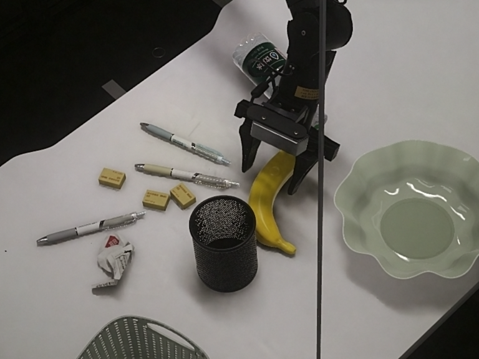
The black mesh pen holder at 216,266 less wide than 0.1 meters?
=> Yep.
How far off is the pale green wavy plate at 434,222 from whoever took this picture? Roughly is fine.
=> About 1.4 meters.
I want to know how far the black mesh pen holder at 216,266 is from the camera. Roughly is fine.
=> About 1.4 meters.
